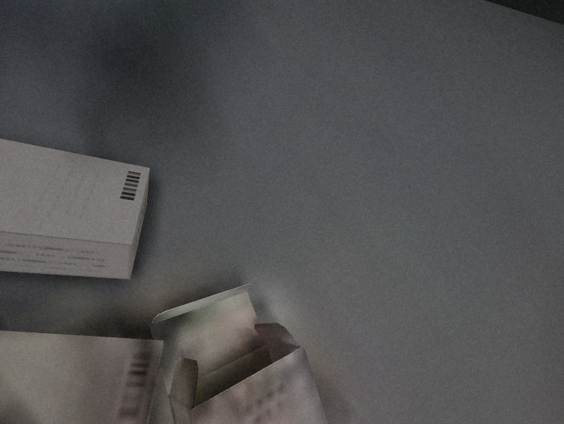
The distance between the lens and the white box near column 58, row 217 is 0.11 meters.
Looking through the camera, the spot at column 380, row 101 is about 0.33 meters away.
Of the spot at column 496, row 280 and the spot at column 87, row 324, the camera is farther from the spot at column 496, row 280.
